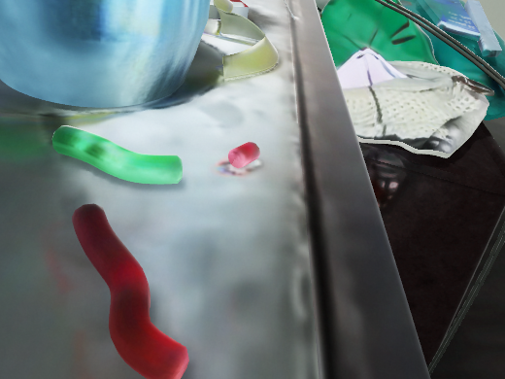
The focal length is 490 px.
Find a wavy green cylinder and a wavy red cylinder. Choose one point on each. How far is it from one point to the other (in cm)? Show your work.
Wavy green cylinder: at (156, 166), depth ≈ 11.1 cm
Wavy red cylinder: at (127, 335), depth ≈ 7.2 cm
Gap in the image plane ≈ 2.6 cm
Depth gap = 11.1 − 7.2 = 3.9 cm
Total distance = √(gap in the image plane² + depth gap²) = √(2.6² + 3.9²) = 4.7 cm
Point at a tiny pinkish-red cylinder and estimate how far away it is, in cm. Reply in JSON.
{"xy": [244, 153], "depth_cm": 12.5}
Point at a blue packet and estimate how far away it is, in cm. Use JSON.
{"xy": [454, 12], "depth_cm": 86.1}
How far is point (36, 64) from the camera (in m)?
0.129
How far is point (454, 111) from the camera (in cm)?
73.6
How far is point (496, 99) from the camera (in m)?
0.767
